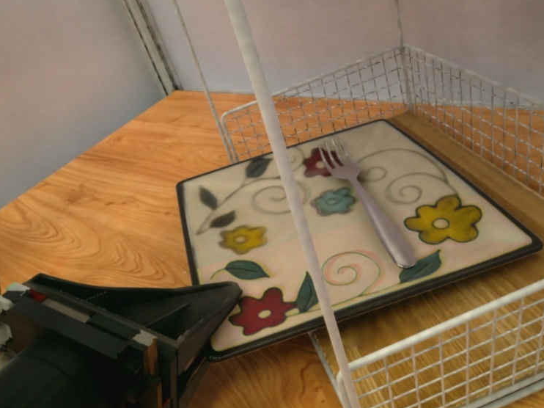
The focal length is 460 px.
The wire shelf at (371, 357) has a depth from the camera of 19.1 centimeters.
The silver fork at (381, 223) is at a depth of 32.4 centimeters.
The distance between the lens and pixel (262, 69) is 11.1 centimeters.
